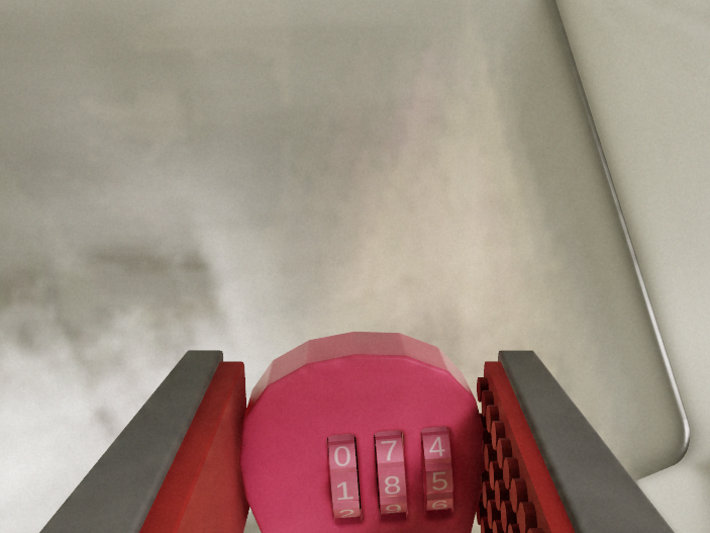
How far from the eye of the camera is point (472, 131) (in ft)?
0.738

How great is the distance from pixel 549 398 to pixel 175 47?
14.9 centimetres

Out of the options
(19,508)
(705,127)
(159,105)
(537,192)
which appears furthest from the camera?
(537,192)

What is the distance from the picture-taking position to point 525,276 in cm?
22.0

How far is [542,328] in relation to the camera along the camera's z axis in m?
0.218

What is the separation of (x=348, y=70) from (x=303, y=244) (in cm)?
5.6

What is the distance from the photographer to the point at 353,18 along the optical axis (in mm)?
217

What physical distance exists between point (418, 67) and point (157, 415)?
16.8cm

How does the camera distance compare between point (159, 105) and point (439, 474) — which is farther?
point (159, 105)

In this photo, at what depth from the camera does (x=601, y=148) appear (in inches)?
9.60

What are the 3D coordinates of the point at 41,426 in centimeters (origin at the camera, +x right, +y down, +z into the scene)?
(-6.7, 3.4, 15.8)

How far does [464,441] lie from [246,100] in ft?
0.434

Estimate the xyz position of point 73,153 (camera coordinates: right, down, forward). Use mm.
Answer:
(-67, -27, 175)

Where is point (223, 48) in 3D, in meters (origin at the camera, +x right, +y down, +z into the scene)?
(-0.035, -0.059, 0.197)

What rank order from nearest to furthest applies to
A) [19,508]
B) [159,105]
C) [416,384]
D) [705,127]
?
1. [416,384]
2. [19,508]
3. [159,105]
4. [705,127]

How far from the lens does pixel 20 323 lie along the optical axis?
0.529ft

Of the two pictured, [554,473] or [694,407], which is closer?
[554,473]

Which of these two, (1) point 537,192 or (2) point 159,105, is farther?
(1) point 537,192

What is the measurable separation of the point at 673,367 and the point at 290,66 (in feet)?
0.497

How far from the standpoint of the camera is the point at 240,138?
0.633ft

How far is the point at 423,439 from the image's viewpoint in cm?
9.0

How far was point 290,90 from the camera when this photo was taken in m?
0.203
